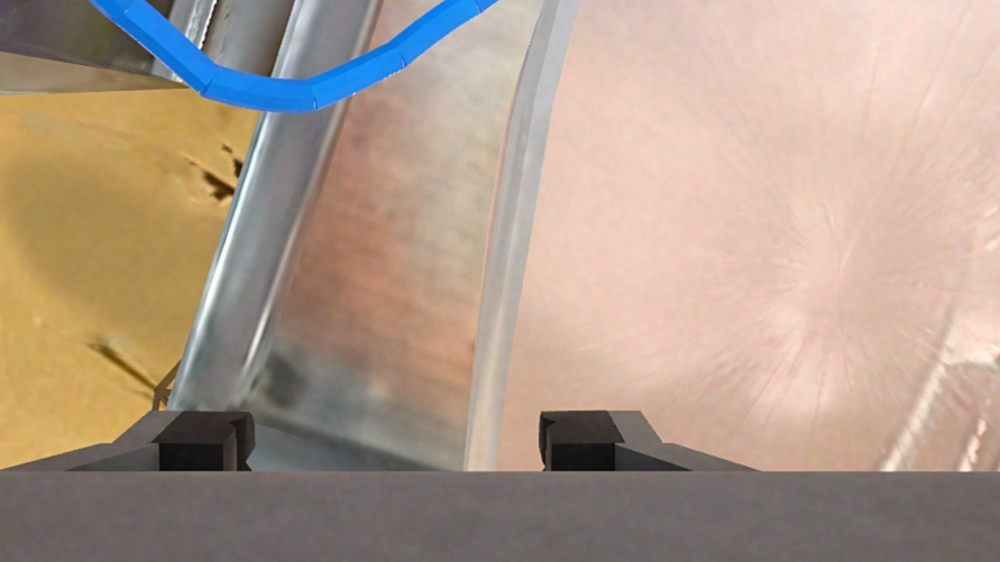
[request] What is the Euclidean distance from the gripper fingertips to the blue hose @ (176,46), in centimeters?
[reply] 18.0 cm away.
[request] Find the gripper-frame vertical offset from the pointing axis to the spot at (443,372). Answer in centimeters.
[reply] It's 5.9 cm down in the gripper's frame.
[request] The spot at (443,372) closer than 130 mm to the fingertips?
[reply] no
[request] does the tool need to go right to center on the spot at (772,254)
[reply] yes
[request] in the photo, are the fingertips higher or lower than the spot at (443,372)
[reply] The fingertips are lower in the photo.
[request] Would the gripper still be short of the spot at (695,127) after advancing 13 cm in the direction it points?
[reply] yes
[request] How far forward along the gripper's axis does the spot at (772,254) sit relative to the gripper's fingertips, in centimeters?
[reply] About 19.3 cm along the axis.
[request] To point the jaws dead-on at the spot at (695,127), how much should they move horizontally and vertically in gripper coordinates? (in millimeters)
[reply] It's 95 mm right and 53 mm up.
